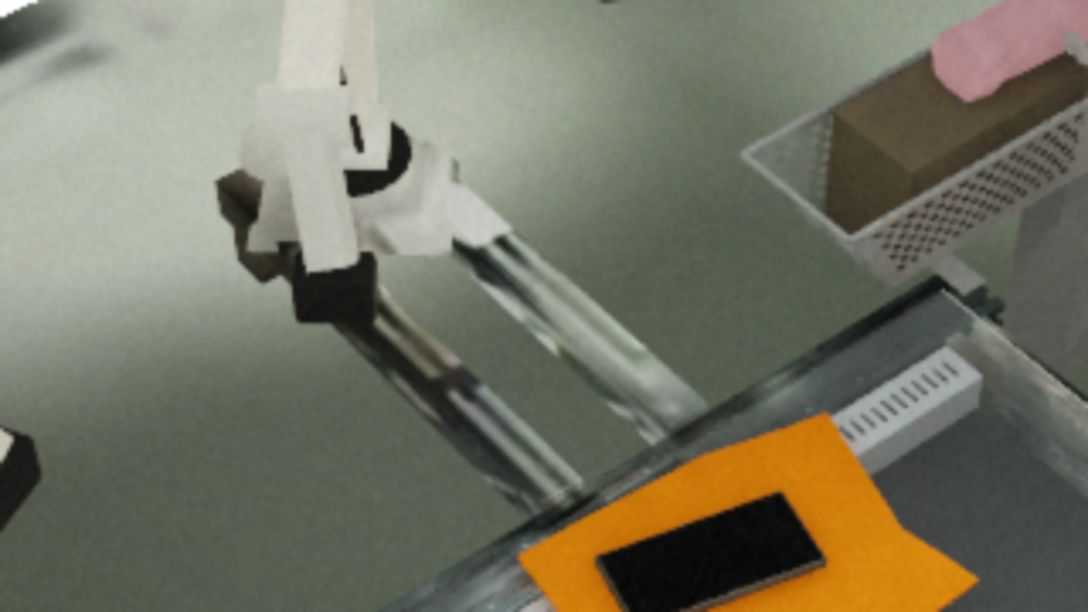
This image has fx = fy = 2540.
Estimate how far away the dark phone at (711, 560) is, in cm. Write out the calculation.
True span ≈ 15.6 cm
Opposite edges: (612, 597), (805, 527)
Span in pixels = √((805 − 612)² + (597 − 527)²) = 205 px
Depth = focal length × true span ÷ span in pixels = 2540 × 15.6 ÷ 205 = 193.3 cm
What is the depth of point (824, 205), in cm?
211.6
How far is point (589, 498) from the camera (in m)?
1.924
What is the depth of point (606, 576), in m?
1.842
